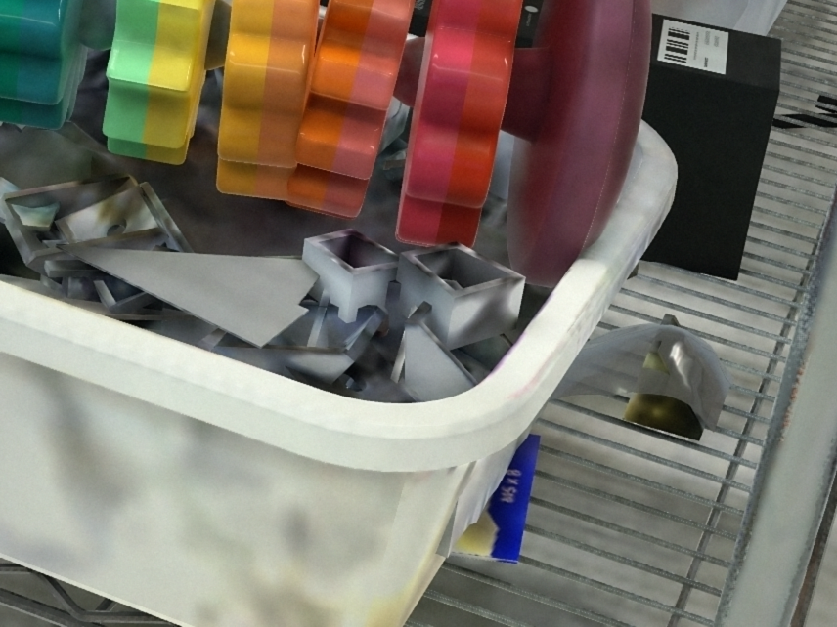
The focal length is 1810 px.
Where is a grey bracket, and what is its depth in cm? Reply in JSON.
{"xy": [471, 313], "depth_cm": 63.2}
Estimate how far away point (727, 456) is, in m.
0.85
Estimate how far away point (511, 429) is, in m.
0.60
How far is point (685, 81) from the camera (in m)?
0.94
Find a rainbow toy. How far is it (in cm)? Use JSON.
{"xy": [569, 173], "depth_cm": 67.6}
